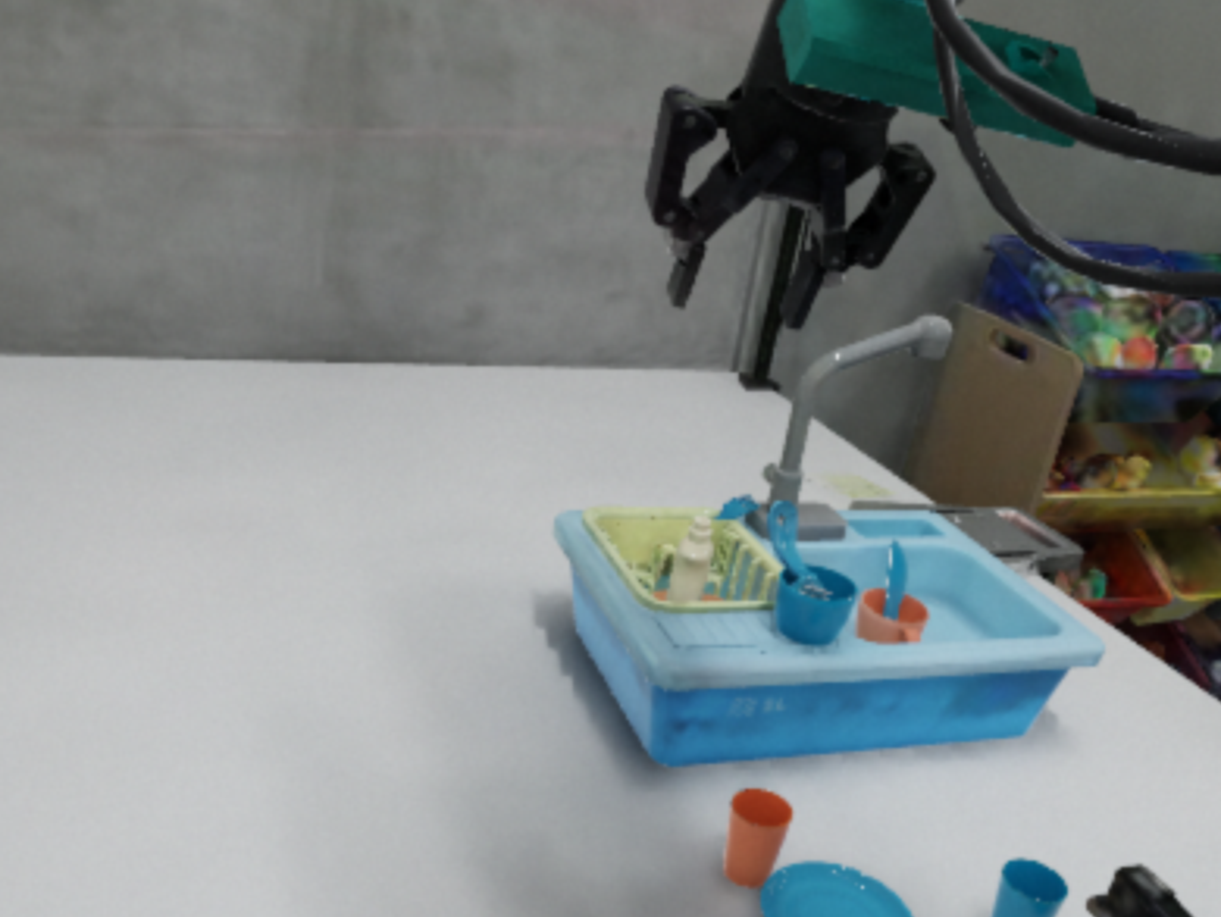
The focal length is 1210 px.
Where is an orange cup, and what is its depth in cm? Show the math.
Pixel: (743, 865)
Edges: (749, 888), (764, 789)
Size in pixels = √((764 − 749)² + (888 − 789)²) = 100 px
True size ≈ 6.4 cm
Depth = focal length × true size ÷ size in pixels = 1210 × 6.4 ÷ 100 = 77.4 cm
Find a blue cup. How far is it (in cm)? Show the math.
Pixel: (815, 627)
Edges: (776, 598), (851, 613)
Size in pixels = √((851 − 776)² + (613 − 598)²) = 76 px
True size ≈ 5.3 cm
Depth = focal length × true size ÷ size in pixels = 1210 × 5.3 ÷ 76 = 84.4 cm
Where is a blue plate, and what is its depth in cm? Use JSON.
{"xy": [834, 899], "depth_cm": 78.1}
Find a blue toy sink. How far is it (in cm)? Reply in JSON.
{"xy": [687, 652], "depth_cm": 83.9}
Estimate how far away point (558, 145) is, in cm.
158.4
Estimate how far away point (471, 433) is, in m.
1.449
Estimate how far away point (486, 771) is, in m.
0.856
